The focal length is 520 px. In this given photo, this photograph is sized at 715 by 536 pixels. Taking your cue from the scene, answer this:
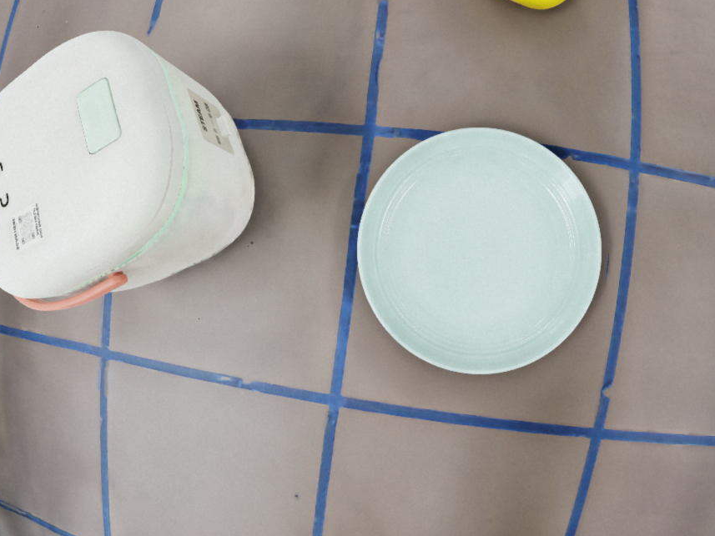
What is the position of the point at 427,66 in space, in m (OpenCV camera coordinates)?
(0.062, -0.179, 0.433)

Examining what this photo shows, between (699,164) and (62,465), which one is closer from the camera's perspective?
(699,164)

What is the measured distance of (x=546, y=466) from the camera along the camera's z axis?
1.364 feet

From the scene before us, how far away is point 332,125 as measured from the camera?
0.45 meters

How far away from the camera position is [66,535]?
1.642 ft

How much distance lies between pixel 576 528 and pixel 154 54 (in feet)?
1.72

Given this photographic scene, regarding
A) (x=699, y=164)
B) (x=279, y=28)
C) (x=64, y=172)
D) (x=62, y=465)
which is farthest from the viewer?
(x=62, y=465)

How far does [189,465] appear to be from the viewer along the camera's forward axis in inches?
18.51

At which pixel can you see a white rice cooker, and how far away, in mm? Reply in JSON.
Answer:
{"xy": [99, 203], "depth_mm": 278}

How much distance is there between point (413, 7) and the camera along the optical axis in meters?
0.43

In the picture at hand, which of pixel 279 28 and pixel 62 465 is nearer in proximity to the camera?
pixel 279 28

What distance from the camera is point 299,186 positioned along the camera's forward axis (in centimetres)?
45.2

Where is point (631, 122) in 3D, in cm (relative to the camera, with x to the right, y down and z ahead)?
(24.2, -13.1, 40.4)

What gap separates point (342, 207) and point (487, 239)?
12.7 centimetres

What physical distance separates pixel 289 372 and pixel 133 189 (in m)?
0.23

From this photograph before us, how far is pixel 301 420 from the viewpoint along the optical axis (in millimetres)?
451

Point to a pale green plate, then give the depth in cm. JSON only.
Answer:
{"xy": [484, 252], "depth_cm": 41.8}

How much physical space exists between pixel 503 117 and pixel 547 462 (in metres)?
0.30

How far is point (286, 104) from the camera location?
454 millimetres
